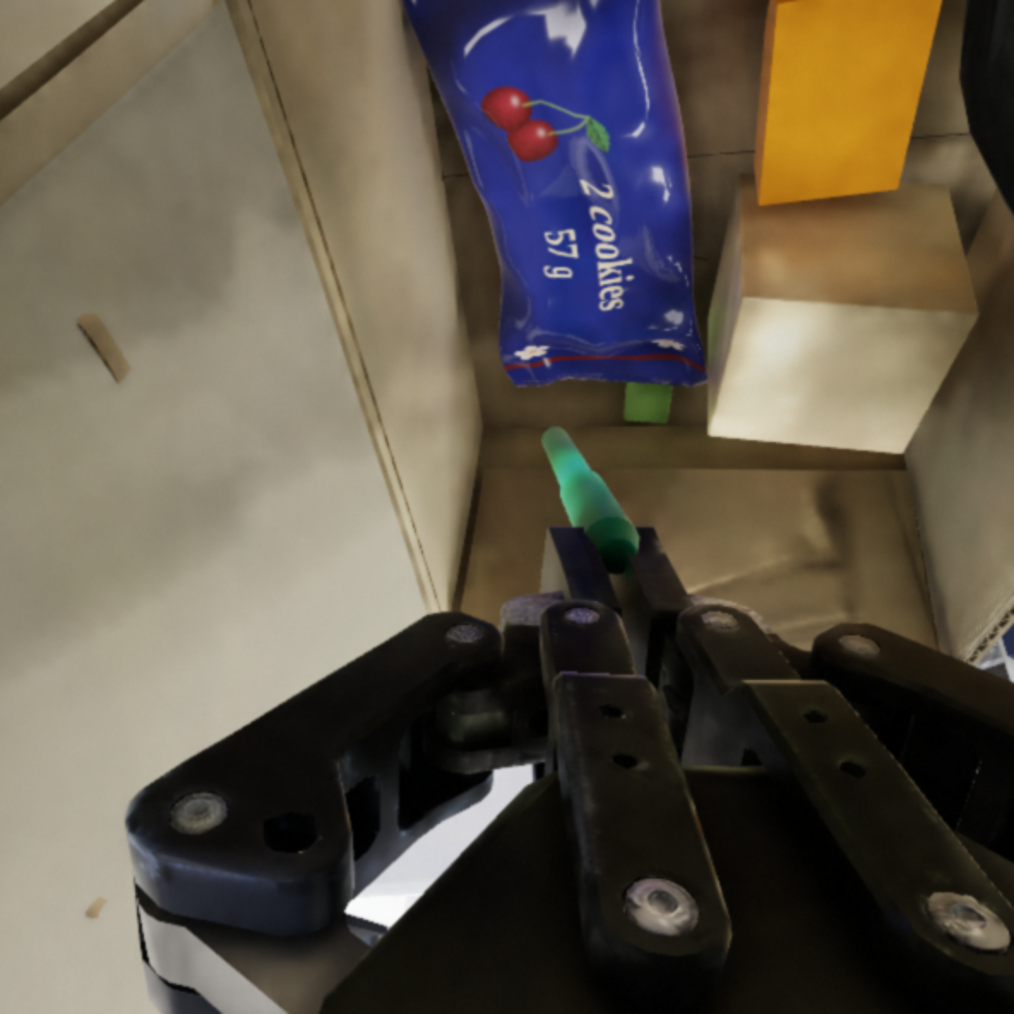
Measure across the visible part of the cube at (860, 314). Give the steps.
Physical size ≈ 6.9 cm
Opposite edges: (710, 307), (976, 321)
Apparent size = √((976 − 710)² + (321 − 307)²) = 266 px
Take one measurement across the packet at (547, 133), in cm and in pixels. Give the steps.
Physical size ≈ 5.4 cm
Opposite edges: (460, 143), (681, 119)
Apparent size = √((681 − 460)² + (143 − 119)²) = 222 px
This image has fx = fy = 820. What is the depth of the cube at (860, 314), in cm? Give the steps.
Depth = focal length × physical size / apparent size = 820 × 6.9 / 266 = 21.3 cm
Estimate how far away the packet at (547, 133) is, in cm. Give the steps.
Depth = focal length × physical size / apparent size = 820 × 5.4 / 222 = 19.9 cm
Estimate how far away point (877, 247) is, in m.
0.21
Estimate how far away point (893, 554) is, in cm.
26.2
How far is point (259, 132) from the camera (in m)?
0.13
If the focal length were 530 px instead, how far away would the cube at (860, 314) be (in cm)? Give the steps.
Depth = focal length × physical size / apparent size = 530 × 6.9 / 266 = 13.7 cm
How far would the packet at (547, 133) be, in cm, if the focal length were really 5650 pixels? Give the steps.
Depth = focal length × physical size / apparent size = 5650 × 5.4 / 222 = 137.4 cm
